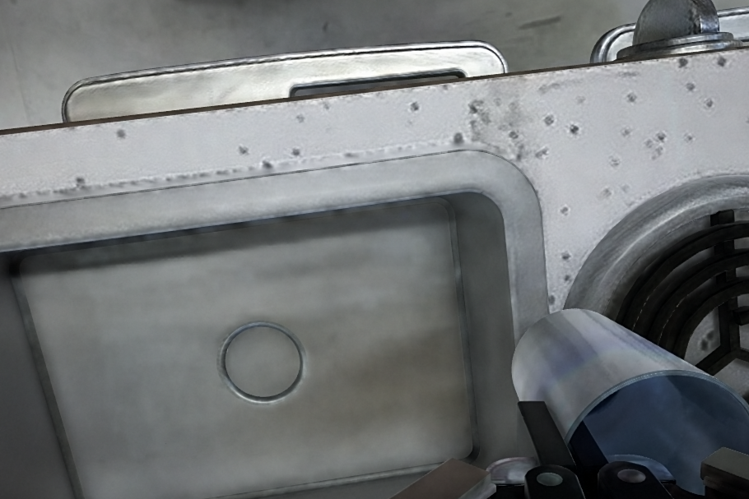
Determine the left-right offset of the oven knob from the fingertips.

7.7 cm right

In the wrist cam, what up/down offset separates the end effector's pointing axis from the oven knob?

12.6 cm up

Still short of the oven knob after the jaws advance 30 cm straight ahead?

no

